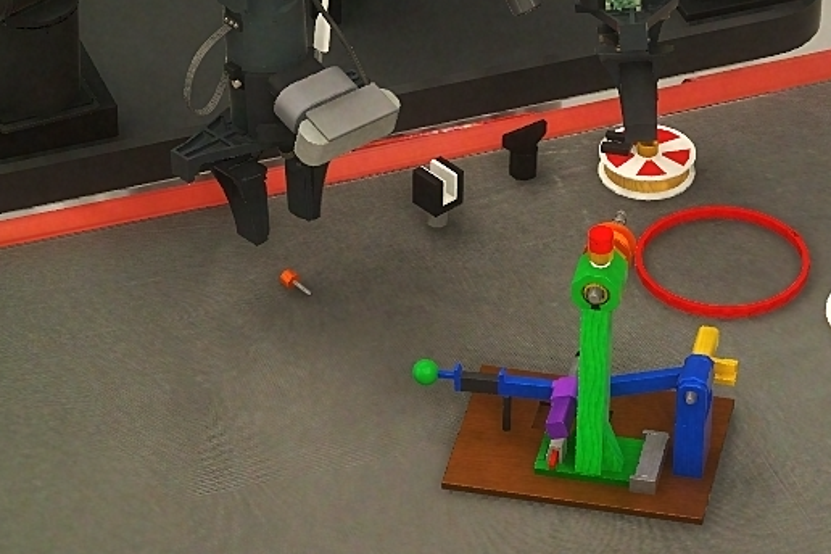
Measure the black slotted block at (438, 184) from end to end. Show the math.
True size ≈ 5.2 cm
Endpoints: (438, 156), (438, 227)
Size in pixels = 227 - 156 = 71 px
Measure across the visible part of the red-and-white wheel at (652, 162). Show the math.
True size ≈ 6.9 cm
Endpoints: (601, 162), (694, 162)
Size in pixels = 694 - 601 = 93 px
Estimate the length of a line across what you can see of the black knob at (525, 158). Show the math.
True size ≈ 4.2 cm
Endpoints: (525, 125), (525, 179)
Size in pixels = 179 - 125 = 54 px
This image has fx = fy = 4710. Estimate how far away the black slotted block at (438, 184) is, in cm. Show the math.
Depth = focal length · true size / size in pixels = 4710 · 5.2 / 71 = 345.0 cm
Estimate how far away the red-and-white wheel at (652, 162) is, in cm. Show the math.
Depth = focal length · true size / size in pixels = 4710 · 6.9 / 93 = 349.5 cm
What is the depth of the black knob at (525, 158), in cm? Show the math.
Depth = focal length · true size / size in pixels = 4710 · 4.2 / 54 = 366.3 cm
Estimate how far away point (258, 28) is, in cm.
324.6
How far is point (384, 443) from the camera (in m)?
3.24
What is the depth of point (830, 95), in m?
3.60
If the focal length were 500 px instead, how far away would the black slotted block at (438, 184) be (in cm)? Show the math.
Depth = focal length · true size / size in pixels = 500 · 5.2 / 71 = 36.6 cm
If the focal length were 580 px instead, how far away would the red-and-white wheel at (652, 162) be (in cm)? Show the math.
Depth = focal length · true size / size in pixels = 580 · 6.9 / 93 = 43.0 cm
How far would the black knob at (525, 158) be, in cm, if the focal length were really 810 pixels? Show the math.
Depth = focal length · true size / size in pixels = 810 · 4.2 / 54 = 63.0 cm
